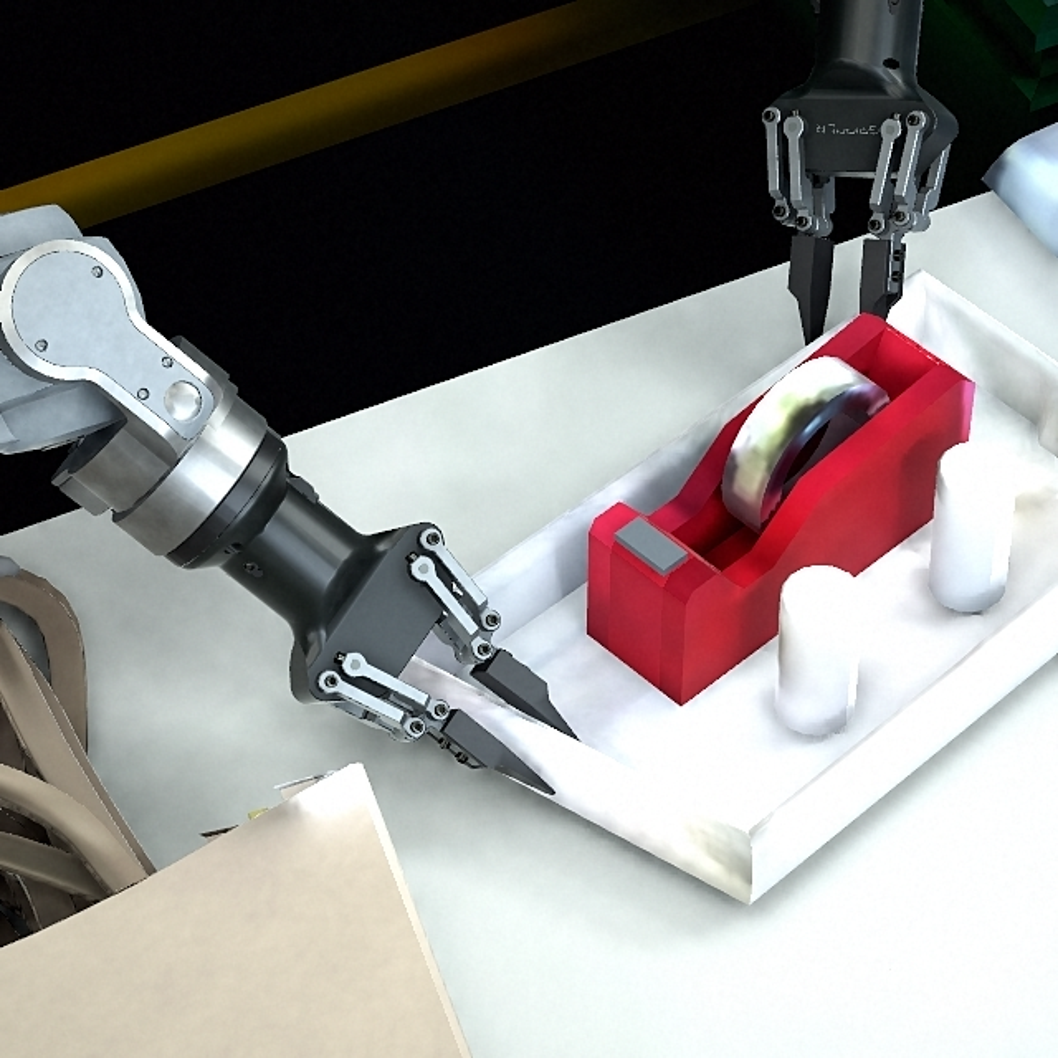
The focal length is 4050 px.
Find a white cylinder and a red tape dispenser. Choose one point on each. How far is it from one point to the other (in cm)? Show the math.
White cylinder: at (971, 529), depth ~ 180.2 cm
Red tape dispenser: at (832, 485), depth ~ 179.4 cm
Gap across the image ~ 6.5 cm
Depth gap = 180.2 - 179.4 = 0.8 cm
Straight-line distance = sqrt(gap across the image**2 + depth gap**2) = sqrt(6.5**2 + 0.8**2) = 6.5 cm
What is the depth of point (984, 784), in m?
1.79
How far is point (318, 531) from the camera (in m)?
1.71
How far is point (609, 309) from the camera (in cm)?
308.2
